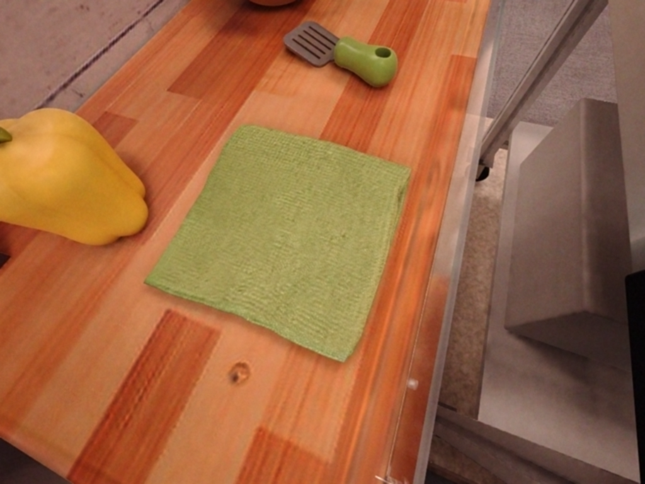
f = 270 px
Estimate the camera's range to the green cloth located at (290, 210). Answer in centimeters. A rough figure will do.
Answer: Somewhere near 14 cm.
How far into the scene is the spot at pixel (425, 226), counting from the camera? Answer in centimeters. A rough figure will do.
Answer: It's roughly 14 cm from the lens.
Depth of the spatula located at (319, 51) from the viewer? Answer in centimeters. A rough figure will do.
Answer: Roughly 19 cm from the viewpoint.
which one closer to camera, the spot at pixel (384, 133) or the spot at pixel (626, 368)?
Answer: The spot at pixel (384, 133) is the nearer one.
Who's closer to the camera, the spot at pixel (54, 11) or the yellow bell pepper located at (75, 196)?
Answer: I'd say the yellow bell pepper located at (75, 196).
